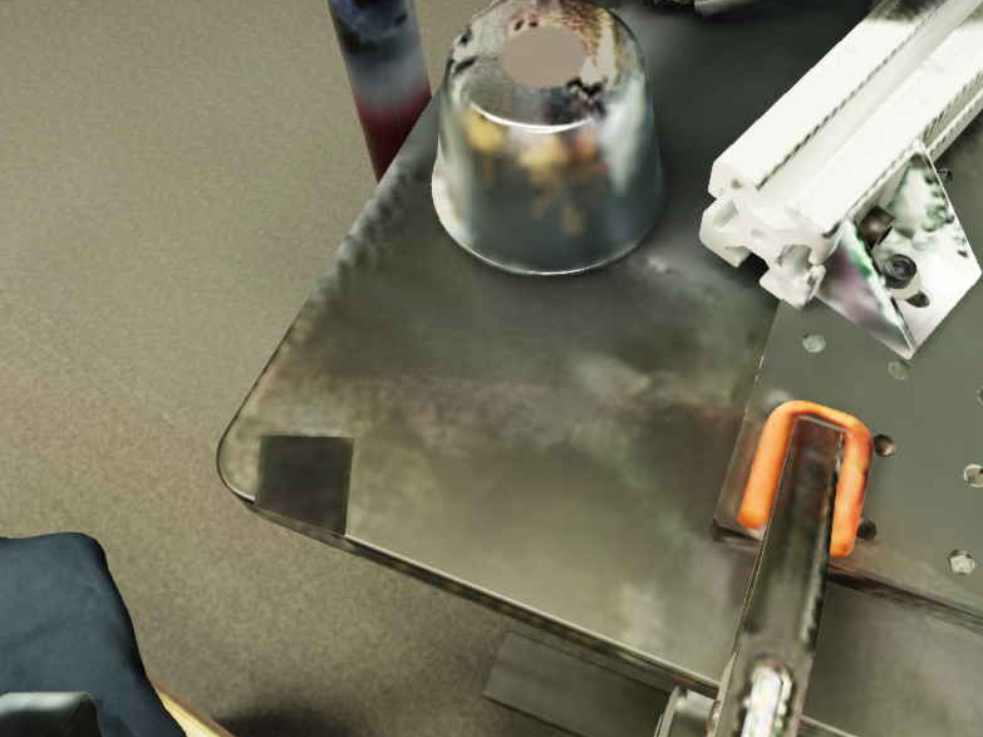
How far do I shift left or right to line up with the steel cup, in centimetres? I need to move sideways to line up with the steel cup, and the move is 1.1 cm to the left.
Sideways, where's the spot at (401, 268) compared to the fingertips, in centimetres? Laterally, the spot at (401, 268) lies away from the gripper tips by 6.0 cm to the left.
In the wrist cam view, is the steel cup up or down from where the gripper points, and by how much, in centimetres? For the arm to point straight at the steel cup, its up/down shift in the gripper's own frame is 3.1 cm up.
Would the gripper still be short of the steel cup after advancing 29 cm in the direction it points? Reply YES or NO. NO
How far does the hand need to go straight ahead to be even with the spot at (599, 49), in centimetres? Ignoring sideways offset, the spot at (599, 49) is ahead of the fingertips along the gripper's pointing direction by 20.8 cm.
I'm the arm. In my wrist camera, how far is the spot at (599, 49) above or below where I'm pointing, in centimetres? Aligning the fingers with the spot at (599, 49), as seen in the wrist camera, takes a vertical move of 5.5 cm up.
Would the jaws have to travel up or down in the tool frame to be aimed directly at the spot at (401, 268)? To aim directly at the spot at (401, 268), the end effector must shift, in its own frame, down.
